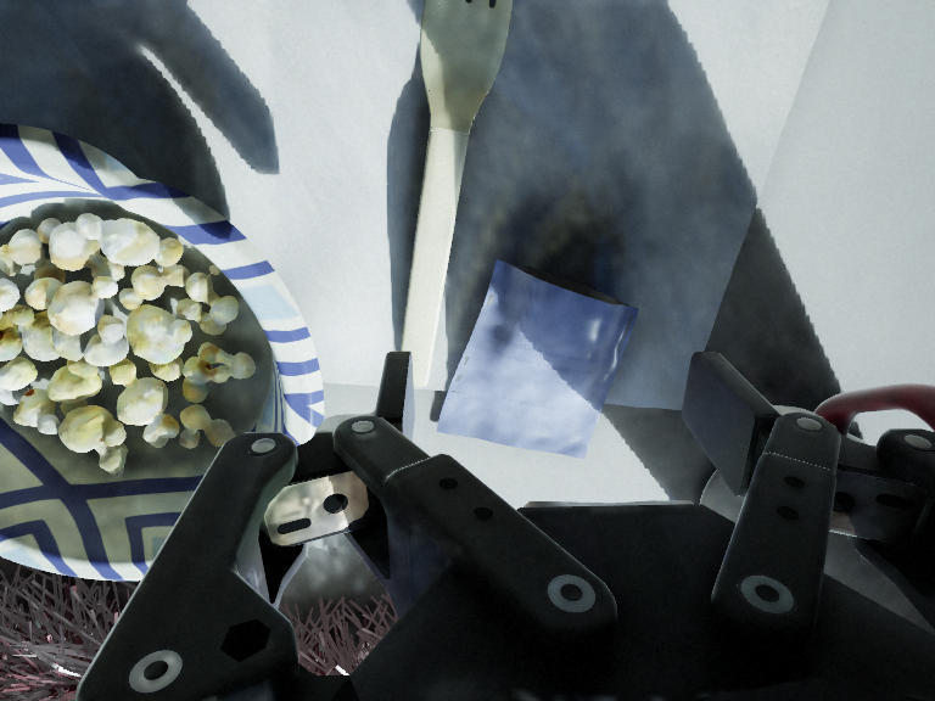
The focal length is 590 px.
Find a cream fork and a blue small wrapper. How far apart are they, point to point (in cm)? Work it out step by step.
Cream fork: pixel (464, 77), depth ≈ 17.1 cm
Blue small wrapper: pixel (542, 323), depth ≈ 18.0 cm
Difference in the image plane ≈ 7.5 cm
Depth difference = 18.0 − 17.1 = 0.9 cm
Total distance = √(difference in the image plane² + depth difference²) = √(7.5² + 0.9²) = 7.6 cm
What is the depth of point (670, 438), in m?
0.228
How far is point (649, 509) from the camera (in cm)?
10.0
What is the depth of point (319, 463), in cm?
11.6
